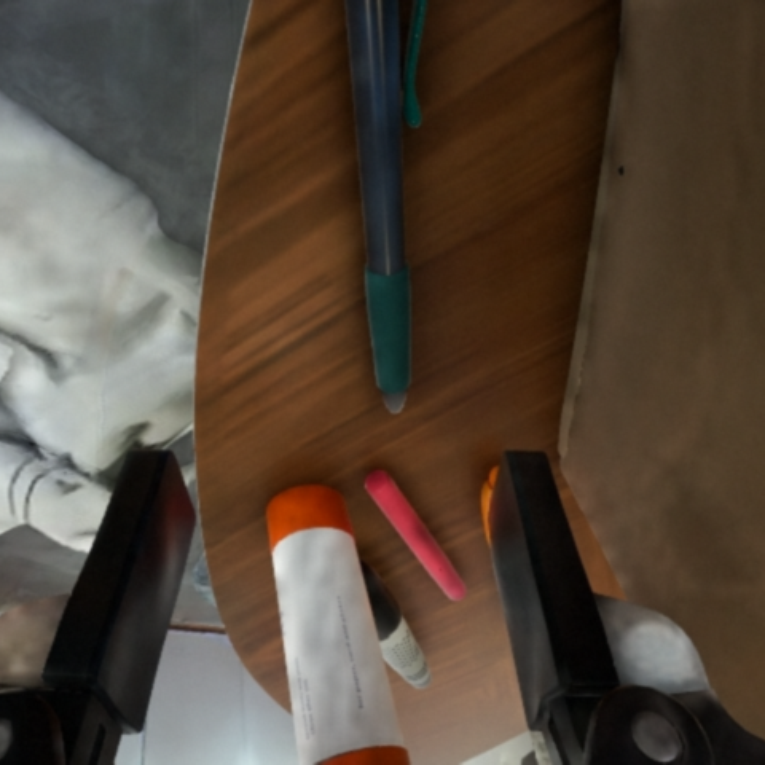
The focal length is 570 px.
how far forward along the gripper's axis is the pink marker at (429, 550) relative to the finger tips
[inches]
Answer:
around 1.9 in
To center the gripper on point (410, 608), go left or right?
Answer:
right
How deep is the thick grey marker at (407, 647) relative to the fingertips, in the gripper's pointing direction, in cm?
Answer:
around 4.2 cm
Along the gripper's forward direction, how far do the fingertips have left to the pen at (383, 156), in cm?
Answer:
around 4.5 cm
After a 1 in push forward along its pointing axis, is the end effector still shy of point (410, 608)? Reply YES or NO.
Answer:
YES
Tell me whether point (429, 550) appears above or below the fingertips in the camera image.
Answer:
below
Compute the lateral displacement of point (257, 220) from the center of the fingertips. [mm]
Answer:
left: 18 mm
